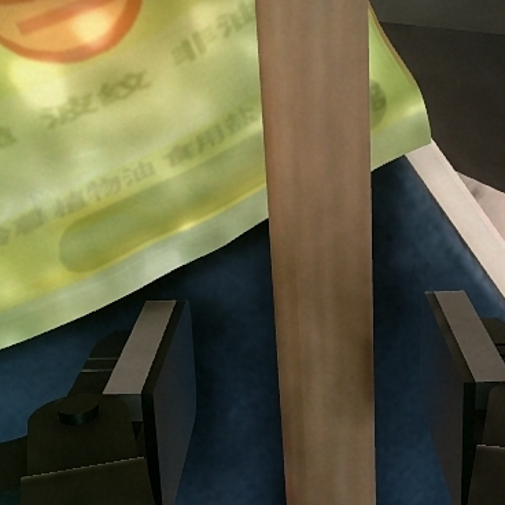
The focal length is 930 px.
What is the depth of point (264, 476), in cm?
17.8
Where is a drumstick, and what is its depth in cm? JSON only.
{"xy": [335, 22], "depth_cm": 12.3}
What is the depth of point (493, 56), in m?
0.476
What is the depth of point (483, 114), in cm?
55.4
